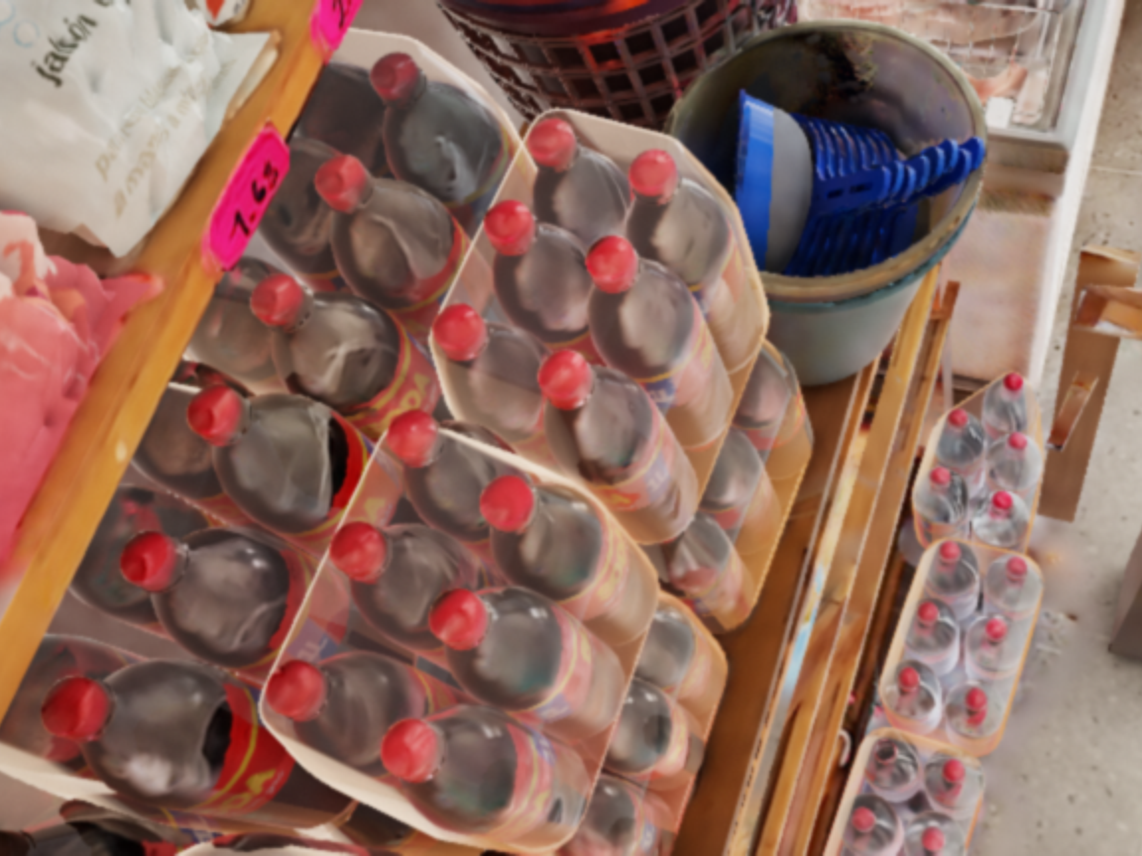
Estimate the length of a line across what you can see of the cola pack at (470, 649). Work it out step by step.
True size ~ 19.7 cm
Edges: (394, 815), (552, 471)
Size in the image = sqrt((552 - 394)**2 + (815 - 471)**2) = 379 px
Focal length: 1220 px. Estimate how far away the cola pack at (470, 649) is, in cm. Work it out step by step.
Depth = focal length * true size / size in the image = 1220 * 19.7 / 379 = 63.4 cm
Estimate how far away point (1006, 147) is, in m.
1.407
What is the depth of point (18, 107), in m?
0.459
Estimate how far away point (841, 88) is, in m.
1.038
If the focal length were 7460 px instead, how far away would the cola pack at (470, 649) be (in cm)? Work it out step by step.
Depth = focal length * true size / size in the image = 7460 * 19.7 / 379 = 387.8 cm
